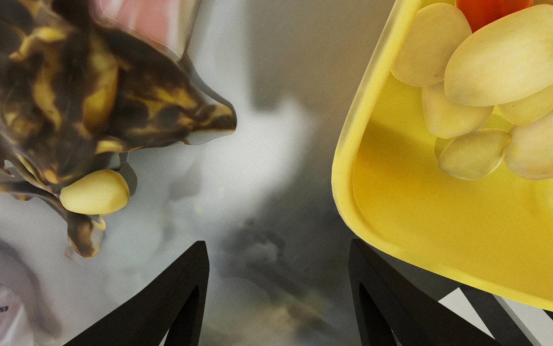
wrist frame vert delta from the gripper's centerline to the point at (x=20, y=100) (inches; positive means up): +1.4
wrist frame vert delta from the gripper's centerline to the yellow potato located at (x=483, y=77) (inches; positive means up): +2.0
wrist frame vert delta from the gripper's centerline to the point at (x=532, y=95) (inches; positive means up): +1.4
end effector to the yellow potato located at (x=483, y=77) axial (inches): 2.2
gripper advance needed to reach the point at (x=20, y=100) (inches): 2.9
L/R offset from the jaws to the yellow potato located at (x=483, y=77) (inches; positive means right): +3.6
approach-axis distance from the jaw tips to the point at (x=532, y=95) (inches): 3.0
